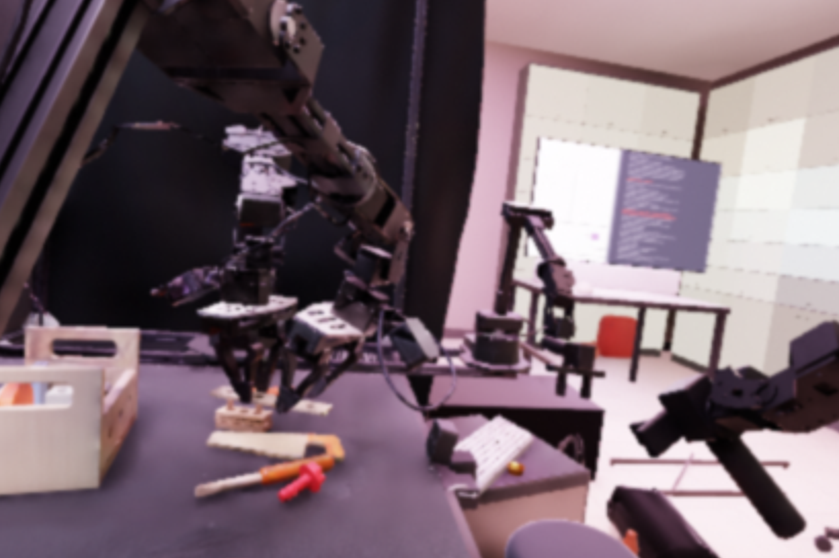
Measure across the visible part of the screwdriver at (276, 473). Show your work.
True size ≈ 15.1 cm
Edges: (195, 492), (334, 460)
Size in pixels = √((334 - 195)² + (492 - 460)²) = 143 px
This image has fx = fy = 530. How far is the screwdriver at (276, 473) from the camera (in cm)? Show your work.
Depth = focal length · true size / size in pixels = 530 · 15.1 / 143 = 56.0 cm
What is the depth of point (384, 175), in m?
1.228
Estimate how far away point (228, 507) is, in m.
0.547
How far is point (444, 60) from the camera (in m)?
1.233
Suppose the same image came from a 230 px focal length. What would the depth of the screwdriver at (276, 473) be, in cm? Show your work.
Depth = focal length · true size / size in pixels = 230 · 15.1 / 143 = 24.3 cm
